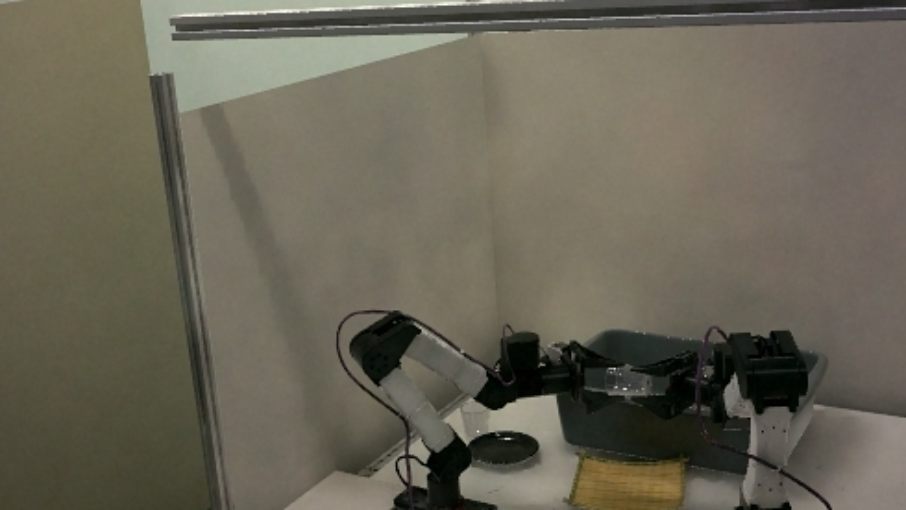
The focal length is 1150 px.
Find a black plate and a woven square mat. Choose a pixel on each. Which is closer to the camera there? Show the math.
Black plate: at (496, 444), depth ≈ 250.7 cm
Woven square mat: at (609, 496), depth ≈ 224.0 cm
Compare the depths: 224.0 < 250.7
Closer to the camera: woven square mat
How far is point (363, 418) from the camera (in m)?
2.515
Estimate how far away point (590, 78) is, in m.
2.685
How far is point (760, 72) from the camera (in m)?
2.459
